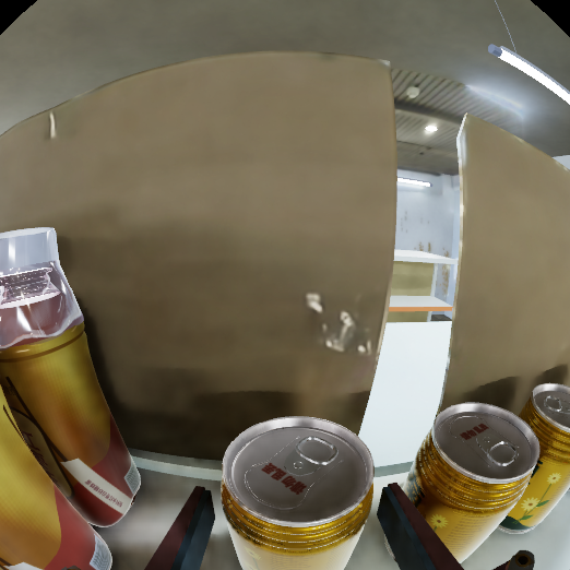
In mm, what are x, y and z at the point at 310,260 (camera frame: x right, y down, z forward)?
(13, -12, 132)

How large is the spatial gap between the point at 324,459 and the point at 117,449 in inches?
5.15

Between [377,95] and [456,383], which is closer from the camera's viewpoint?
[377,95]

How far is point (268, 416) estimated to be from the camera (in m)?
0.163

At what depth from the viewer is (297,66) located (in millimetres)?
101

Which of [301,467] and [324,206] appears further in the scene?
[324,206]

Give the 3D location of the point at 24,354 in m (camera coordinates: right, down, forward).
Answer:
(-0.115, 0.028, 0.076)

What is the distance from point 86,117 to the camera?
10.2 centimetres

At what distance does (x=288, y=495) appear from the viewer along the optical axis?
7.2 centimetres

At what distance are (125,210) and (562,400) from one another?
28.3cm

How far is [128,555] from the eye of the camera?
0.264 feet

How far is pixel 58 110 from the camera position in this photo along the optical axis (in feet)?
0.319

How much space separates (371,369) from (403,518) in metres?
0.093

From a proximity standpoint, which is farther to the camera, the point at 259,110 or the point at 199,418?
the point at 199,418

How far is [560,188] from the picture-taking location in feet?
0.381

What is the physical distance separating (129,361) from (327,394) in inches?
5.09

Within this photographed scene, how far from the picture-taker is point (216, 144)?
11.3cm
